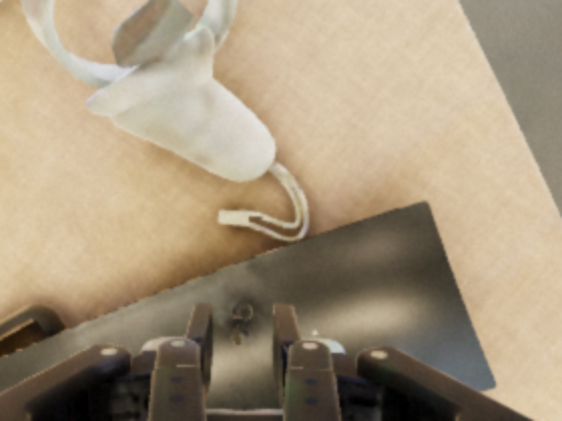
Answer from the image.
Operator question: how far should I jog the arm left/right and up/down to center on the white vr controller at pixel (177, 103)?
Adjust 1.2 in left and 3.2 in up.

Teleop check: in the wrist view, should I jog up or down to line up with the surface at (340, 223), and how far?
You need 0.6 in up.

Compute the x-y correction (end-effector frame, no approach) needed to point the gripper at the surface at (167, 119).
That's 1.4 in left and 2.9 in up.

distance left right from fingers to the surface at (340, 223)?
2.1 in right, roughly.

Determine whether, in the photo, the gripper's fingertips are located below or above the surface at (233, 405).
In the photo, the gripper's fingertips are above the surface at (233, 405).

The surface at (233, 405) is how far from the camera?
12.5 in, roughly.

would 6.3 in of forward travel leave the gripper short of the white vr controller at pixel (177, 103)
No.

